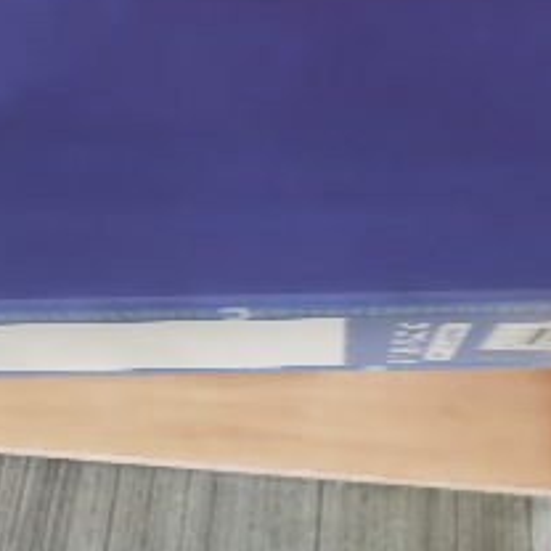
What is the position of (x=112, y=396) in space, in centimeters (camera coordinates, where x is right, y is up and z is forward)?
(-13.8, -10.4, 57.8)

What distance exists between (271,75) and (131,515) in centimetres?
58.5

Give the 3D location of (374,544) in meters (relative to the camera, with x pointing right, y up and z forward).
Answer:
(0.090, -0.241, 0.582)

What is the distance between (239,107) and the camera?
0.315ft

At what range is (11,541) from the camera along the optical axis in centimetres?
61.2

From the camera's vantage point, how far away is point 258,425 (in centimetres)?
55.8

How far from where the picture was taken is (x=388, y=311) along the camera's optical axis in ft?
0.284

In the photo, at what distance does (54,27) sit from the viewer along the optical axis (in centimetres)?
10.4

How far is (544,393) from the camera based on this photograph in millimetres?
545

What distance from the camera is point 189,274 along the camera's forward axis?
8.7cm

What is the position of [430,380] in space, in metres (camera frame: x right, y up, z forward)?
(0.134, -0.090, 0.559)

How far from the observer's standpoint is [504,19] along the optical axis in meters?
0.098

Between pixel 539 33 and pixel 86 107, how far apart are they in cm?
6.7

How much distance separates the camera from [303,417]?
55.7 cm

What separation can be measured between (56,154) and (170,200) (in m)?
0.018
